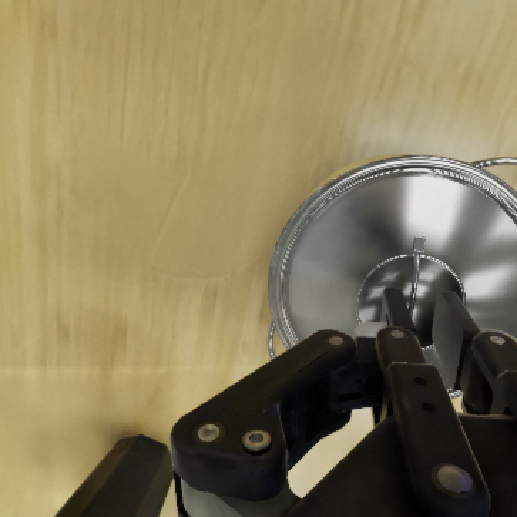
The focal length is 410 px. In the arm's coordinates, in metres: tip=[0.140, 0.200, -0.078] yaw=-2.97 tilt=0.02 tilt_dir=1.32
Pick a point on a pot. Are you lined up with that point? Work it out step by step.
Pot: pixel (271, 346)
Where the gripper would land: (411, 297)
Offset right in the picture ≈ -0.064 m
Offset up in the picture ≈ -0.042 m
Picture right, in the arm's axes = (cos(yaw), sin(yaw)) = (cos(-2.97), sin(-2.97)) = (-0.985, -0.171)
Picture up, in the arm's axes = (-sin(yaw), cos(yaw)) = (0.171, -0.985)
Move = offset right · picture right + offset up · picture up = -0.064 · (-0.985, -0.171) + (-0.042) · (0.171, -0.985) = (0.056, 0.052) m
Goal = tip + move = (0.140, 0.200) + (0.056, 0.052) = (0.196, 0.252) m
Length of the move = √(0.056² + 0.052²) = 0.076 m
Lined up (within 0.02 m)? 0.076 ≥ 0.02, so no
